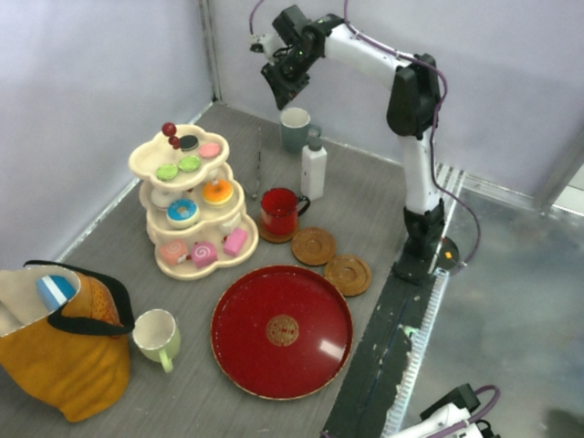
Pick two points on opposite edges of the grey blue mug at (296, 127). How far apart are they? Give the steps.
Physical size ≈ 10.4 cm
Opposite edges: (281, 140), (310, 117)
Apparent size = √((310 - 281)² + (140 - 117)²) = 37 px
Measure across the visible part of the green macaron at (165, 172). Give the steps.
Physical size ≈ 4.5 cm
Opposite edges: (156, 172), (178, 172)
Apparent size = 178 - 156 = 22 px
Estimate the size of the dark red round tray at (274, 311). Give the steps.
Physical size ≈ 30.6 cm
Opposite edges: (209, 332), (353, 332)
Apparent size = 353 - 209 = 144 px
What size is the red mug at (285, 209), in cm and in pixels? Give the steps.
Physical size ≈ 11.5 cm
Opposite edges: (285, 187), (285, 235)
Apparent size = 235 - 187 = 48 px
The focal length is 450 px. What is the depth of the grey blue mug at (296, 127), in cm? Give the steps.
Depth = focal length · physical size / apparent size = 450 · 10.4 / 37 = 126.5 cm
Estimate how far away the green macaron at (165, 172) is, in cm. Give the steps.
Depth = focal length · physical size / apparent size = 450 · 4.5 / 22 = 92.0 cm
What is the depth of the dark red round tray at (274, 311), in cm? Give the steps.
Depth = focal length · physical size / apparent size = 450 · 30.6 / 144 = 95.6 cm
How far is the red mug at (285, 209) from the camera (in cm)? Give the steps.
Depth = focal length · physical size / apparent size = 450 · 11.5 / 48 = 107.8 cm
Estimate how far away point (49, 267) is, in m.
0.721
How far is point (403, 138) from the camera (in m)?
0.883
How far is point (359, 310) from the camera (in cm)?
100.8
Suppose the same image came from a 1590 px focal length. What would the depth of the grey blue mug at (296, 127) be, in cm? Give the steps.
Depth = focal length · physical size / apparent size = 1590 · 10.4 / 37 = 446.9 cm
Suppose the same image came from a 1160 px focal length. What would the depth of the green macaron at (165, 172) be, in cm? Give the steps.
Depth = focal length · physical size / apparent size = 1160 · 4.5 / 22 = 237.3 cm
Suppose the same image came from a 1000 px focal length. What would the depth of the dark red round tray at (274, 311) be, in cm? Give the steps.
Depth = focal length · physical size / apparent size = 1000 · 30.6 / 144 = 212.5 cm
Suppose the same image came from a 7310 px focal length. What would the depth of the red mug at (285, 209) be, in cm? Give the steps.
Depth = focal length · physical size / apparent size = 7310 · 11.5 / 48 = 1751.4 cm
